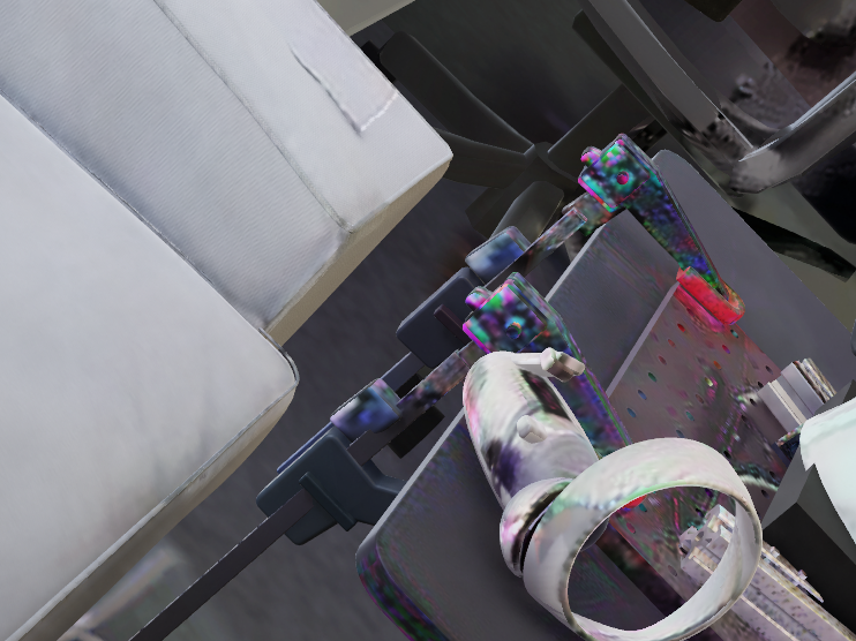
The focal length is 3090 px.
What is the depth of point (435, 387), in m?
1.33
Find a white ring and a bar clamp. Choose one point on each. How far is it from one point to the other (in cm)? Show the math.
White ring: pixel (570, 518), depth ≈ 119.4 cm
Bar clamp: pixel (603, 182), depth ≈ 152.6 cm
Offset in the image plane ≈ 16.0 cm
Depth offset = 152.6 − 119.4 = 33.2 cm
Distance = √(offset in the image plane² + depth offset²) = √(16.0² + 33.2²) = 36.9 cm
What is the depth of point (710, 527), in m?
1.33
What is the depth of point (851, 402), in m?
1.40
